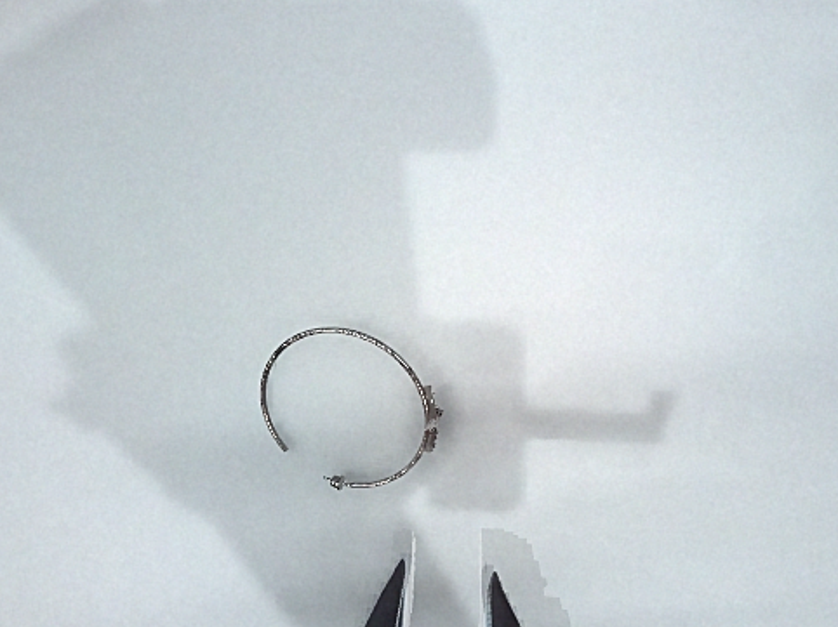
[request] Sideways adjustment for pixel column 317, row 409, in inches?
[reply] left: 1.6
[request] How much does the wrist need to advance for the fingertips to be even with the silver hoop near column 425, row 391, in inches? Just the number.
[reply] 1.7
[request] find the forward offset of pixel column 317, row 409 from the fingertips along the gripper's axis
Answer in inches. Just the number.
[reply] 2.0
